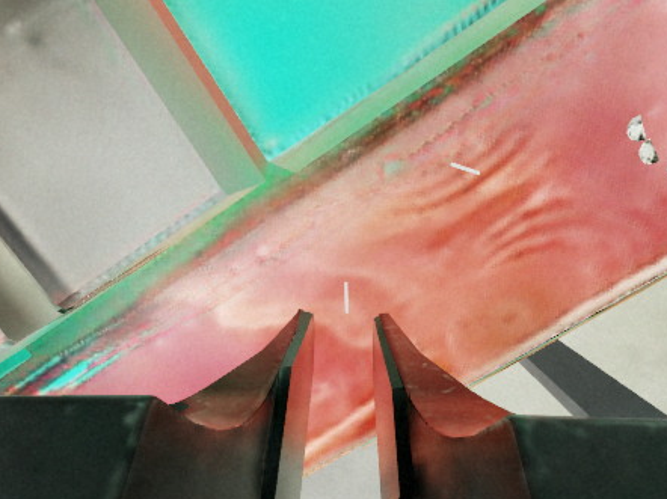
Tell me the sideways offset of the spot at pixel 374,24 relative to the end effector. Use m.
right 0.006 meters
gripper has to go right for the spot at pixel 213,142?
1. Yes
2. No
2. No
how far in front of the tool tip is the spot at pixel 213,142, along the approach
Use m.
0.008 meters
